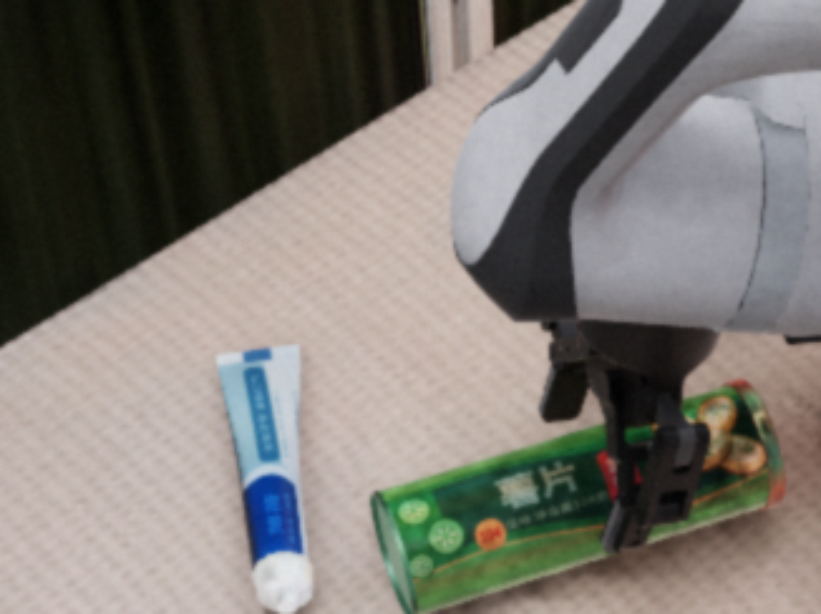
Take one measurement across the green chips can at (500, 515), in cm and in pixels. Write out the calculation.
Actual size: about 6.7 cm
Endpoints: (483, 458), (520, 583)
Size in pixels = sqrt((520 - 483)^2 + (583 - 458)^2) = 130 px
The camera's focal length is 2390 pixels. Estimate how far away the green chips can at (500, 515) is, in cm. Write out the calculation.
Distance = focal length * actual size / size in pixels = 2390 * 6.7 / 130 = 123.2 cm
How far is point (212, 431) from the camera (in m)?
1.325
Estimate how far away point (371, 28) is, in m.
1.680
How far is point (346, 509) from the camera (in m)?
1.289
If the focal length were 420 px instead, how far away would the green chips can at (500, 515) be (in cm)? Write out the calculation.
Distance = focal length * actual size / size in pixels = 420 * 6.7 / 130 = 21.6 cm
